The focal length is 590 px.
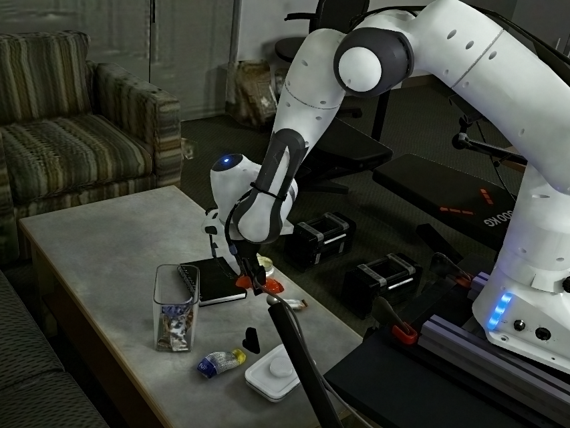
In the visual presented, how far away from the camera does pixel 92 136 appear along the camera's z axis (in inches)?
94.31

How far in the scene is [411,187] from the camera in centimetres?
244.7

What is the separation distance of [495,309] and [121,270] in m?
1.03

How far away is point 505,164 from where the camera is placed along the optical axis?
6.398 ft

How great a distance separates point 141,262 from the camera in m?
1.69

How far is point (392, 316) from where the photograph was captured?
107.9 centimetres

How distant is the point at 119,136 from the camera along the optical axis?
2456mm

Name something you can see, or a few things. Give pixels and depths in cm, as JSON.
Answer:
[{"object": "blue packet", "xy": [232, 358], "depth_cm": 135.7}, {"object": "clear container", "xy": [174, 320], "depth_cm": 133.0}, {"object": "black equipment", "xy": [404, 283], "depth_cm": 235.5}]

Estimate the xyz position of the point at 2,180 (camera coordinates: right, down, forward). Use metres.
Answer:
(-0.988, -0.118, 2.030)

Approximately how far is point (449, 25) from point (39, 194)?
1.74 metres

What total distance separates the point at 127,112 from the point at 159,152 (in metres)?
0.26

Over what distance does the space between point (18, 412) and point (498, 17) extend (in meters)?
1.20

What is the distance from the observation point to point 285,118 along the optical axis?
1043mm

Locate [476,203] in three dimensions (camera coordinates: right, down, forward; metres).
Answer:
(0.761, -0.041, 2.388)

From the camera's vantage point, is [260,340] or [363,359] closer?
[363,359]

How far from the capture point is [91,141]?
2.35 meters

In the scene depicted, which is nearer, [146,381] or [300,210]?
[146,381]
